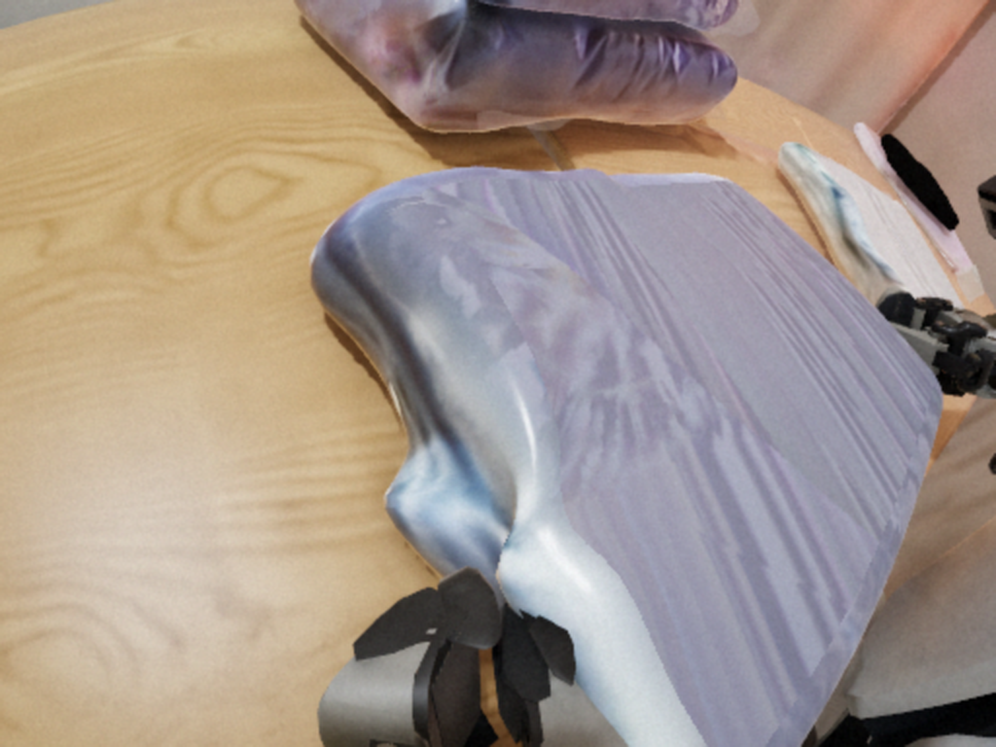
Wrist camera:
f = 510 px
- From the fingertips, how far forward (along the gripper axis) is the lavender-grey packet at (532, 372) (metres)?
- around 0.030 m
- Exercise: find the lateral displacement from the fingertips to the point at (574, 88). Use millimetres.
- right by 48 mm
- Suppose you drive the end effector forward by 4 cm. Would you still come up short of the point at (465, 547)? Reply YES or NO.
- NO
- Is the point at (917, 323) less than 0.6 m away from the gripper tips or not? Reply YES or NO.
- YES
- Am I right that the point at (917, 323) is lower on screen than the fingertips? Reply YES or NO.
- NO
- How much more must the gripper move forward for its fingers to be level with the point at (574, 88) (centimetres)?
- around 25.0 cm
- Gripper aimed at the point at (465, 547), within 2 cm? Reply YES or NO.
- YES
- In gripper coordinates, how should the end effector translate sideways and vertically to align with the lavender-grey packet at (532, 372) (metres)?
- right by 0.009 m / up by 0.051 m
